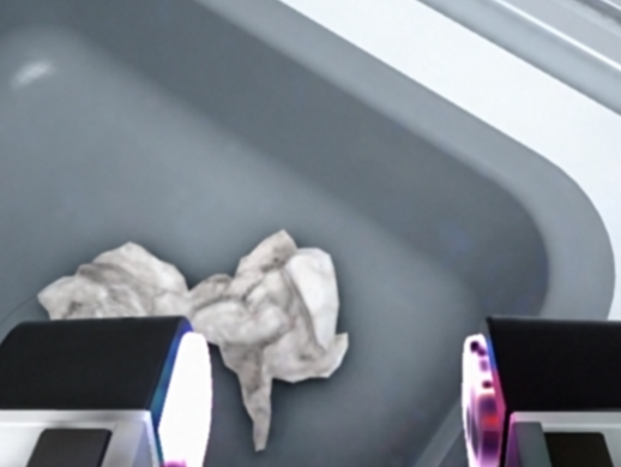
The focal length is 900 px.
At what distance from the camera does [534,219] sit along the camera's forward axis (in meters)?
0.224

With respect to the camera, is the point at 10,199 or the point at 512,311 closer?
the point at 512,311

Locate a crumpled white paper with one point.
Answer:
(284,322)

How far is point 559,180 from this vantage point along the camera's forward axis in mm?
227

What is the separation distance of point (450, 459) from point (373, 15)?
127mm

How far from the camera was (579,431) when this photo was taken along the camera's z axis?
0.117 meters

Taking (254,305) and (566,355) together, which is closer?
(566,355)

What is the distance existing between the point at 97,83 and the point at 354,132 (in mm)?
108

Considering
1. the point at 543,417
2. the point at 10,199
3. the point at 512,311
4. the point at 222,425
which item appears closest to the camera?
the point at 543,417

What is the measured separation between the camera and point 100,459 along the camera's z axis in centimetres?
11.6

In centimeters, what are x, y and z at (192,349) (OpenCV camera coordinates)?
(-1.8, 1.8, 14.1)

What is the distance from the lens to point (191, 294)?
27.1 centimetres

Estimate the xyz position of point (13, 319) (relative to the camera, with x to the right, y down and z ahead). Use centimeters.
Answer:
(-9.0, 2.6, 27.8)

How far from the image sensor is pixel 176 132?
30.5 centimetres

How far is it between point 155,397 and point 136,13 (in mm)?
181

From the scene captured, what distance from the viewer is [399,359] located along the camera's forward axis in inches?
10.75

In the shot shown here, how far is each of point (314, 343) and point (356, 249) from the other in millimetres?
37

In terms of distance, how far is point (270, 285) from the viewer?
266 millimetres
